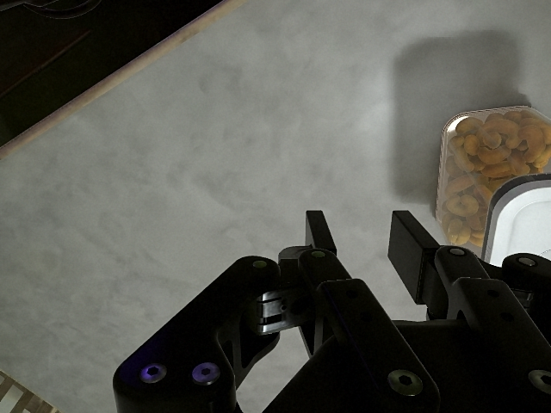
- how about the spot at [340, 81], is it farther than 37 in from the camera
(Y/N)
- N.
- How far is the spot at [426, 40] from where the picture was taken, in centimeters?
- Roughly 37.7 cm.
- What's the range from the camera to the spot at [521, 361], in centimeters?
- Close to 7.6 cm.
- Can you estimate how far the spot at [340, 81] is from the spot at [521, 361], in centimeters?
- Close to 36.1 cm.
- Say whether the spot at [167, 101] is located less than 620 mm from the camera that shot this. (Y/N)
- Y.
